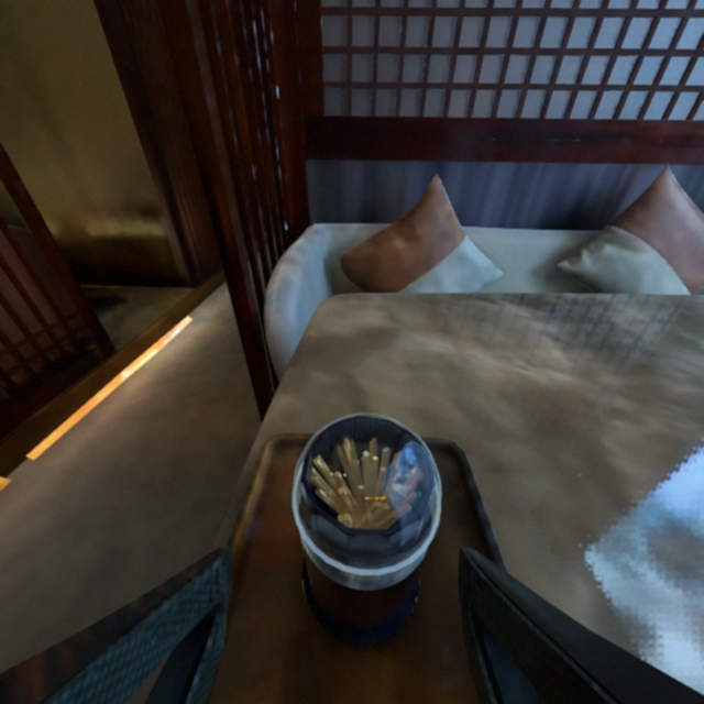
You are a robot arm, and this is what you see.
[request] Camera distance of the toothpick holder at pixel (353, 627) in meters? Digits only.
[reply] 0.094
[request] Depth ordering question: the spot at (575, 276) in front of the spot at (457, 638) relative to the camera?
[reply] No.
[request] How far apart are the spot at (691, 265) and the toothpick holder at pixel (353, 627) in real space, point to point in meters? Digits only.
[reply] 1.359
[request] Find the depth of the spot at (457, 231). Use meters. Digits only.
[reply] 0.906
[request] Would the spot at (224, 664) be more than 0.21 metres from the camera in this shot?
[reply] No.
